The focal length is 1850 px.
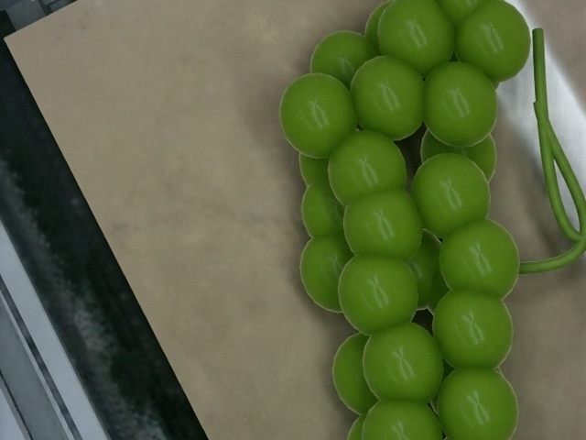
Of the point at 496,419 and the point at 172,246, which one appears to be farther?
the point at 172,246

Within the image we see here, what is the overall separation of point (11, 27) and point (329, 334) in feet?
0.432

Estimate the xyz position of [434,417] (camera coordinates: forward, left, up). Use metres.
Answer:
(0.457, -0.035, -0.049)

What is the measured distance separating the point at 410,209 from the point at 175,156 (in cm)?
8.0

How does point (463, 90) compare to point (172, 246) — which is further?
point (172, 246)

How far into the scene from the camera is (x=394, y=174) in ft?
1.540

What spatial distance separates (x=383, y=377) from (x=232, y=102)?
0.102 metres

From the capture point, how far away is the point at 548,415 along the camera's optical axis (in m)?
0.488

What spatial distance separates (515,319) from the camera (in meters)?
0.495

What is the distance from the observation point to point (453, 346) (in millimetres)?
458

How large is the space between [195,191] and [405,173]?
6.7 cm

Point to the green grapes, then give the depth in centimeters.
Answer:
(354,270), 46.4 centimeters

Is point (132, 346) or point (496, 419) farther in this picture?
point (132, 346)

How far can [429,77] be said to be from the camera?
477mm

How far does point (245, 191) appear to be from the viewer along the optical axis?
0.510 metres

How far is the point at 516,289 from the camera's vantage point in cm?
49.7

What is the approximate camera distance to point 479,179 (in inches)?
18.42

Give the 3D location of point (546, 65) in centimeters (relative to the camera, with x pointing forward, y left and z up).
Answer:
(51.2, -7.0, 4.3)
